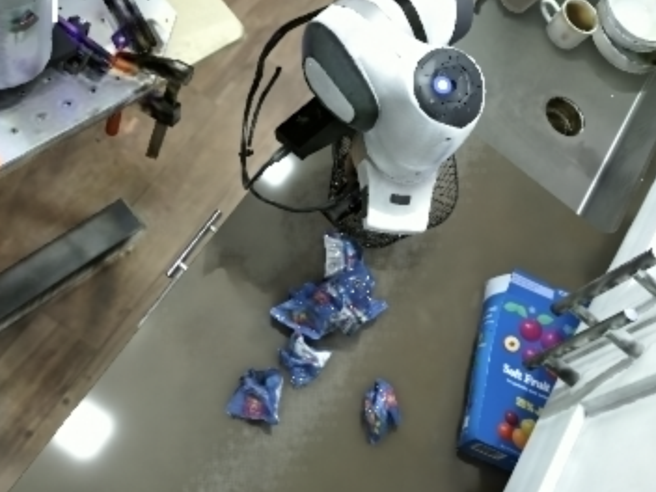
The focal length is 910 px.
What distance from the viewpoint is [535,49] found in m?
1.742

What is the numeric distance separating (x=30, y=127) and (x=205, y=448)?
1.522ft

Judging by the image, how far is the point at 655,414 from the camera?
55.5cm

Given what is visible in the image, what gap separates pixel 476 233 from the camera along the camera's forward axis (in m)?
1.291

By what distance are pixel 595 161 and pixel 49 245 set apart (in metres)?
1.134

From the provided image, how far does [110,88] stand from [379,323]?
0.474 metres

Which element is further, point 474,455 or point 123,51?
point 123,51

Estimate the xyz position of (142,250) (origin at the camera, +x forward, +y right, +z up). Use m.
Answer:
(2.110, -0.429, -0.011)

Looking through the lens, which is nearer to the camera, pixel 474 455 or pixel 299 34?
pixel 474 455

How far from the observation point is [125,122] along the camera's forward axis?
2223 millimetres

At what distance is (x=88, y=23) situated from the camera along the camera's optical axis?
1237 mm

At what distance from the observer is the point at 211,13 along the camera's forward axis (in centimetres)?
133.7

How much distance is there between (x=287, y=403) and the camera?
109.4 centimetres

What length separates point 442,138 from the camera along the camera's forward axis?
2.602ft

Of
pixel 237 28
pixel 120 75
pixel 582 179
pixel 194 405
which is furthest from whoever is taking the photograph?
pixel 582 179

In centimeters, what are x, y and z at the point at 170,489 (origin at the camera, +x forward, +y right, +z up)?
(100.8, -17.6, -27.2)

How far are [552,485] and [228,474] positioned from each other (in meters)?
0.514

